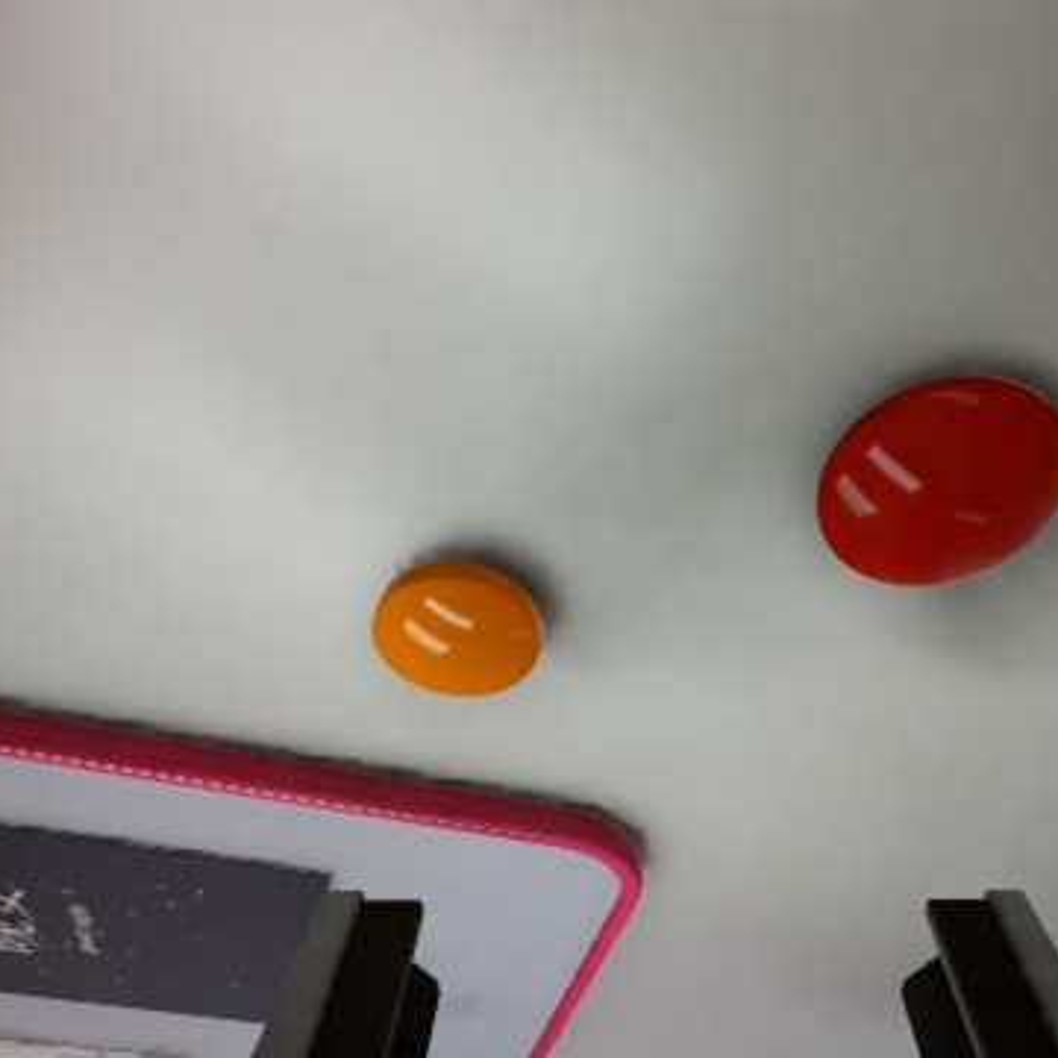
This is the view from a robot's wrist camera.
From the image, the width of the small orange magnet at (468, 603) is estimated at 3cm.
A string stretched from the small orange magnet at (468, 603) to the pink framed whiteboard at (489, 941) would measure 12cm.
